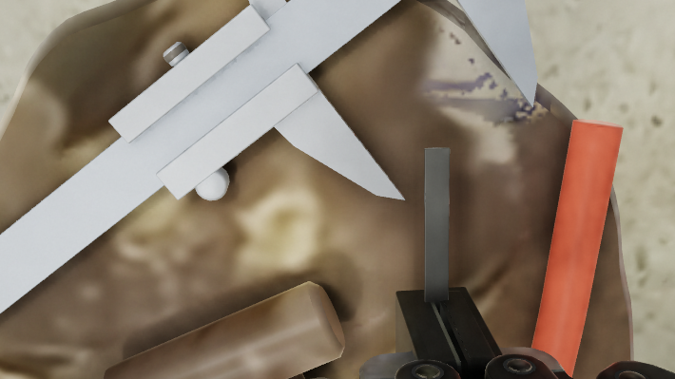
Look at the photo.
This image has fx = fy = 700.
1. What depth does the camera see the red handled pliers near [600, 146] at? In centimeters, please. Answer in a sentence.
The camera is separated from the red handled pliers near [600, 146] by 17.1 centimeters.
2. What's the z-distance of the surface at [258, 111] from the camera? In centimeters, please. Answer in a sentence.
The surface at [258, 111] has a depth from the camera of 17.0 centimeters.
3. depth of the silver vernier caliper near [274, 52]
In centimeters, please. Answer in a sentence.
The silver vernier caliper near [274, 52] has a depth from the camera of 16.7 centimeters.
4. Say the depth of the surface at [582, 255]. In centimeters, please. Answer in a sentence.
The surface at [582, 255] has a depth from the camera of 17.9 centimeters.
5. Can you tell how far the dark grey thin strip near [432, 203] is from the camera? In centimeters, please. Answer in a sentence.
The dark grey thin strip near [432, 203] lies at roughly 16.0 centimeters from the camera.
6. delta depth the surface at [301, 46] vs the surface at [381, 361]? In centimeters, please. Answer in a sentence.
From the viewpoint, the surface at [301, 46] is farther than the surface at [381, 361] by approximately 2.3 centimeters.
